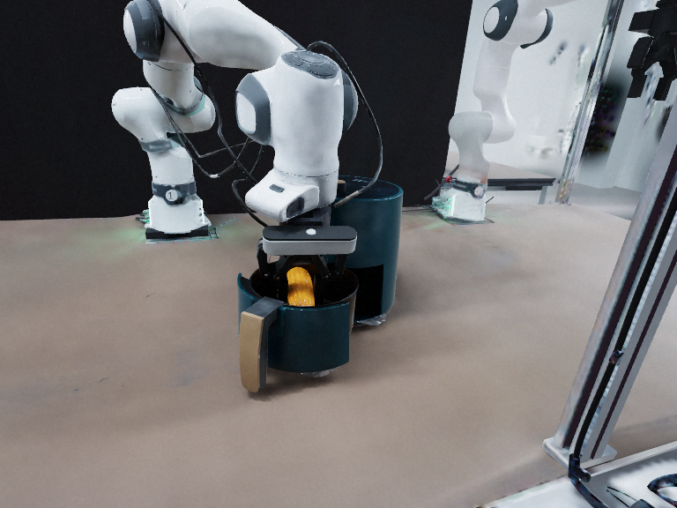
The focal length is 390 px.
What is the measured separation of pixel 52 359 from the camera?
0.622m

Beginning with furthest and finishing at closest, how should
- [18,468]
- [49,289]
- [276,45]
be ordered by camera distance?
[49,289], [276,45], [18,468]

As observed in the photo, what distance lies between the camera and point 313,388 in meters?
0.594

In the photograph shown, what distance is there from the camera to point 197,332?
2.341 ft

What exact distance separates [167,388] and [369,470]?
0.319 metres

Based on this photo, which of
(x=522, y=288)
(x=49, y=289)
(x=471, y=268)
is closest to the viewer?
(x=49, y=289)

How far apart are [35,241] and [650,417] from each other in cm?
141.4

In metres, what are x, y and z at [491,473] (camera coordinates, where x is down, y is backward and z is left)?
(0.269, -0.474, -0.188)

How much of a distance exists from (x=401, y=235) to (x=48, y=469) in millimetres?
1049

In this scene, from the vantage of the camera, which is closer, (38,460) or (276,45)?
(38,460)

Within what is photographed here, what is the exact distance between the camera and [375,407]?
564 mm

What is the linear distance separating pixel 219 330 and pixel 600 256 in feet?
3.789

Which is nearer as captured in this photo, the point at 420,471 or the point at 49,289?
the point at 420,471

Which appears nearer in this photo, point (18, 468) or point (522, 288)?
point (18, 468)

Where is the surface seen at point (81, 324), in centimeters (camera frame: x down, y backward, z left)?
(13.0, -71.6, 47.6)

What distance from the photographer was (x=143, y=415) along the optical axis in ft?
1.728

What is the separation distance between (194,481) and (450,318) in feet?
1.816

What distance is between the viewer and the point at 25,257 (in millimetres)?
968

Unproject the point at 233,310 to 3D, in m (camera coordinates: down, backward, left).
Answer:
(0.115, -0.792, 0.215)

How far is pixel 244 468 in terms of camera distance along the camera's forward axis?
462 millimetres

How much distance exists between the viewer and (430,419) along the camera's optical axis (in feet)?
1.803

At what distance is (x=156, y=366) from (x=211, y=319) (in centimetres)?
15.0

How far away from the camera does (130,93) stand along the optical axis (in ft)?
3.188
